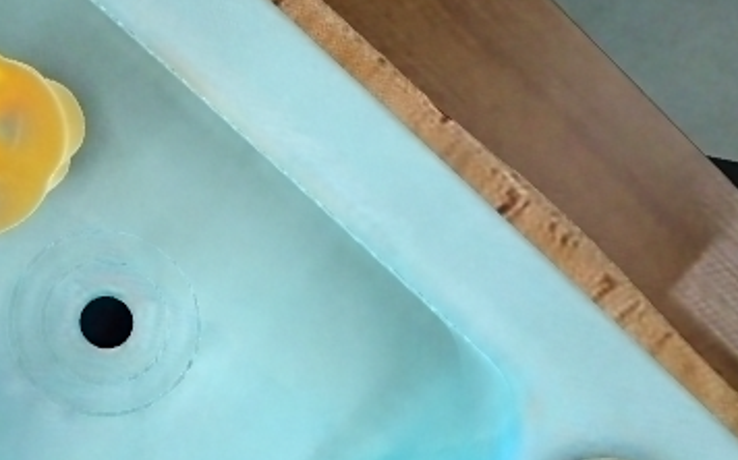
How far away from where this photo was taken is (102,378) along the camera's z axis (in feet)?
0.819

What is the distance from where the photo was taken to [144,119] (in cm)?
23.2

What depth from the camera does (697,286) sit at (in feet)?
0.992

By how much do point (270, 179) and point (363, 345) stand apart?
62 millimetres

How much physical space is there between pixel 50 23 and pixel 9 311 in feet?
0.300

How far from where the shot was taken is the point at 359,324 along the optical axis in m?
0.252

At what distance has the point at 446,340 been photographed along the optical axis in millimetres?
253

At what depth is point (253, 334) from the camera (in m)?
0.249

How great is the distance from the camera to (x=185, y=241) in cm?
24.1

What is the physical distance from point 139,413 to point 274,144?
0.392 ft

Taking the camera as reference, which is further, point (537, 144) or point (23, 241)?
point (537, 144)

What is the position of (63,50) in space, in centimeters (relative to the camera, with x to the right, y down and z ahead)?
(-9.1, -5.4, 22.5)

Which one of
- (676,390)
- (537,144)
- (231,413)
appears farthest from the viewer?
(537,144)

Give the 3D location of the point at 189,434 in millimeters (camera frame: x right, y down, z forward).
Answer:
(-60, 68, 254)

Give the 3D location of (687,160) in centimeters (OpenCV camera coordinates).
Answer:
(11.4, -2.5, 29.2)

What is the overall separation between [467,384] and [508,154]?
8.8cm

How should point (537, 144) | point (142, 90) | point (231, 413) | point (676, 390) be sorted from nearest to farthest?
point (676, 390), point (142, 90), point (231, 413), point (537, 144)

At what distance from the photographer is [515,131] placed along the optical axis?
28.3cm

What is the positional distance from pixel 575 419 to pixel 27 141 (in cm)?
15.1

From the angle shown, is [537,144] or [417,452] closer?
[417,452]

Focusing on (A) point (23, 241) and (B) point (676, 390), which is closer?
(B) point (676, 390)

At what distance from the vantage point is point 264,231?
0.243m

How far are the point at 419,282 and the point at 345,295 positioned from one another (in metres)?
0.062
